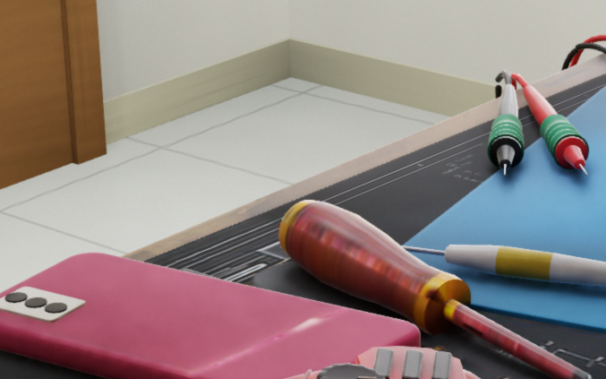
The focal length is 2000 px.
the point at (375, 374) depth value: 61 centimetres.
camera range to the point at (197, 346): 73 centimetres.
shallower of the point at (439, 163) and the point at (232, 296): The point at (232, 296).
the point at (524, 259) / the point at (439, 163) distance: 15 centimetres.
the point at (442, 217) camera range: 88 centimetres.
